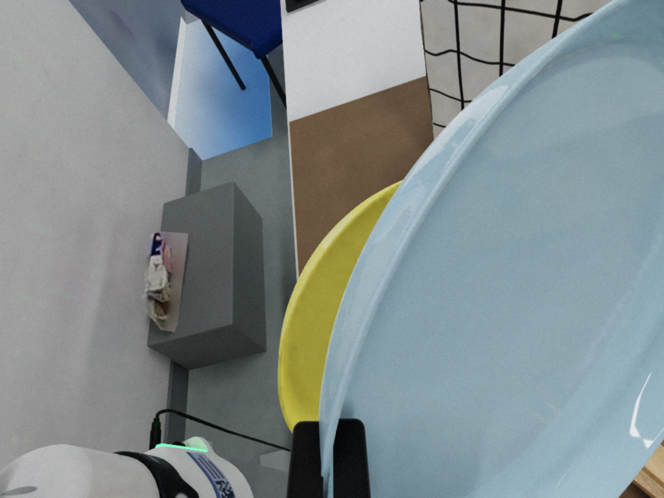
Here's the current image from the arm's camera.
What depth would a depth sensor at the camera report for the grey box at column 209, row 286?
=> 1.25 metres.
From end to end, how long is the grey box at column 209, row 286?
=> 0.53 metres.
